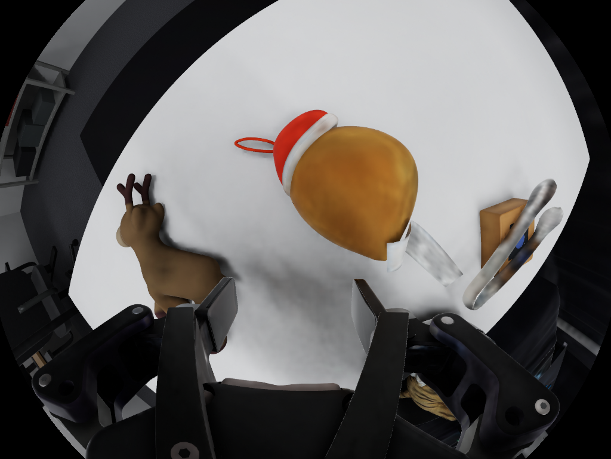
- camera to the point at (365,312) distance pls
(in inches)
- roughly 3.4 inches
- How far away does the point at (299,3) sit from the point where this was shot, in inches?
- roughly 6.8 inches
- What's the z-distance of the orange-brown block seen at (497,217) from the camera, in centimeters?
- roughly 19.0 centimeters
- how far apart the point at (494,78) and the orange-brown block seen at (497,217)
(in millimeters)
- roughly 219 millimeters
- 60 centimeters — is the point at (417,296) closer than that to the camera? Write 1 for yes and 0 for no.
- 1
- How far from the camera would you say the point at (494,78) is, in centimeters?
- roughly 18.2 centimeters
